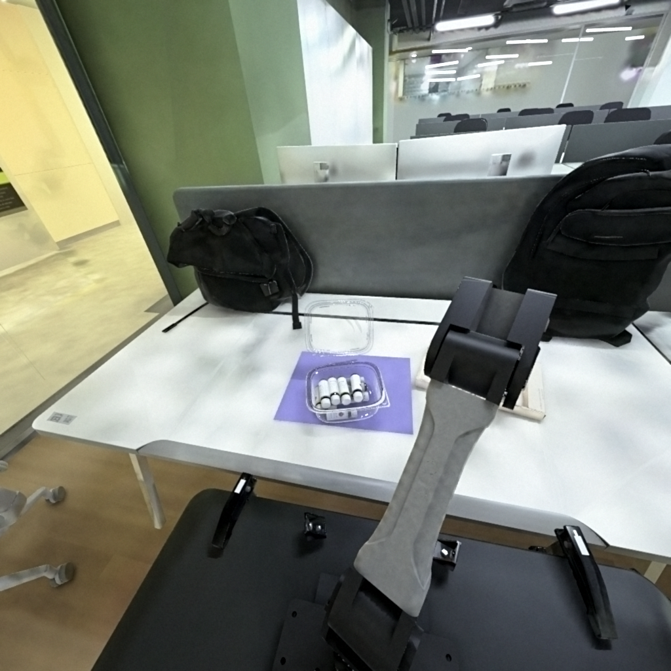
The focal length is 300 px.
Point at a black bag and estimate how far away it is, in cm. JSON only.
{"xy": [250, 242], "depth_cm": 98.9}
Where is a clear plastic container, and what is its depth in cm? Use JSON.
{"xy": [324, 320], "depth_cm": 78.0}
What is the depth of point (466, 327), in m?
0.306
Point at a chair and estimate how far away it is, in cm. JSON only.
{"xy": [19, 502], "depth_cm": 95.9}
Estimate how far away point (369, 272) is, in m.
1.144
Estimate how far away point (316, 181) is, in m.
1.345
